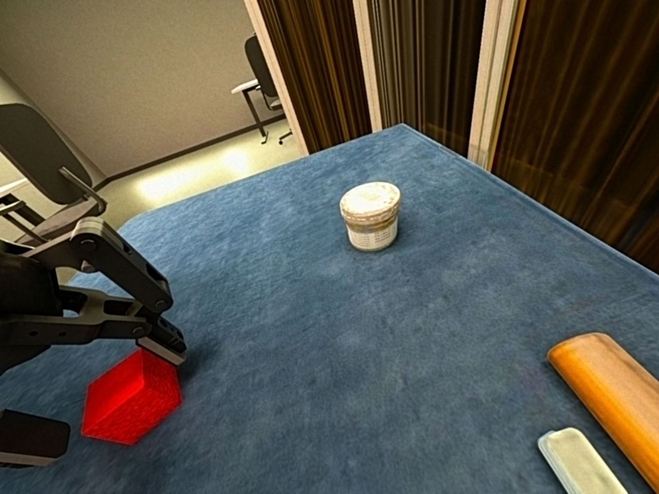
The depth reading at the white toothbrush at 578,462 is 8.6 centimeters.
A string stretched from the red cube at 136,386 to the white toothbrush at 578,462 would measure 21.8 centimeters.
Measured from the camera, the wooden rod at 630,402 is 8.8 centimeters away.
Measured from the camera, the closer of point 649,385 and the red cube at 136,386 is point 649,385.
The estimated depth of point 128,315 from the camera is 13.9 centimeters.
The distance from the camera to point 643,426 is 8.4 centimeters.
